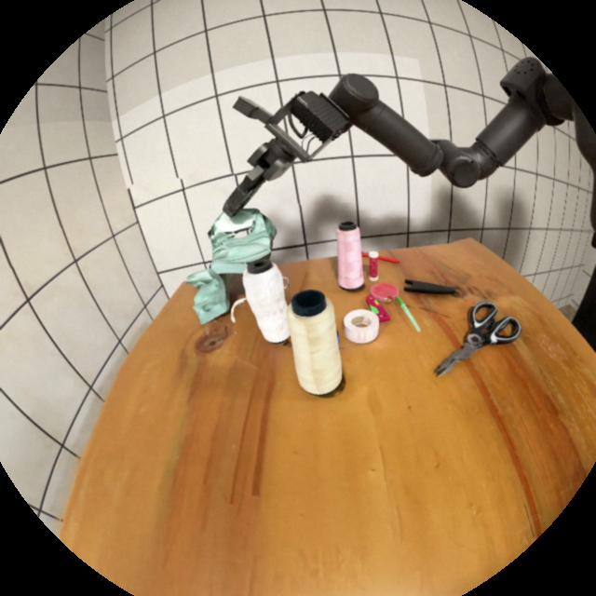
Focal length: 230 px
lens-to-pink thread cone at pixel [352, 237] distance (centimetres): 39
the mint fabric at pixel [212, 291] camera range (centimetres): 50
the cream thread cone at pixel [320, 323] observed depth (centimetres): 21
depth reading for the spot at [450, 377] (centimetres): 25
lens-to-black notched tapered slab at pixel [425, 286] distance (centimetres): 41
